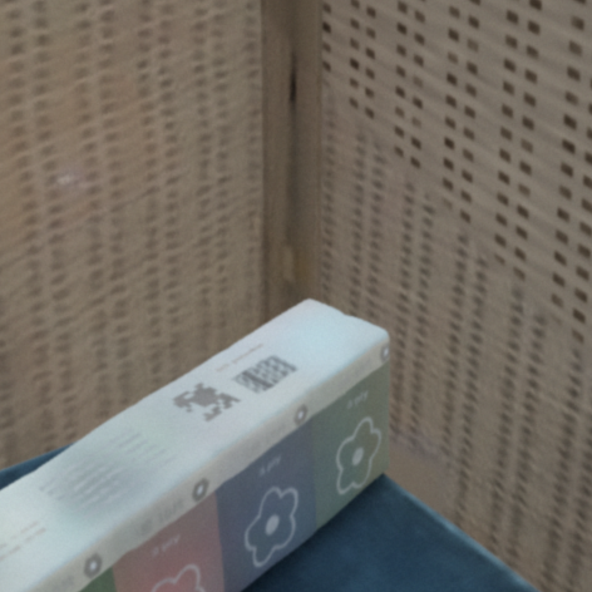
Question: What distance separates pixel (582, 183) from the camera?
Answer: Looks like 91.8 centimeters.

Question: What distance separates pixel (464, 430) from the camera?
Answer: Looks like 113.0 centimeters.

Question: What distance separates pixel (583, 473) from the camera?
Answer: Looks like 100.7 centimeters.

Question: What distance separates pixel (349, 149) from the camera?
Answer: Looks like 116.3 centimeters.

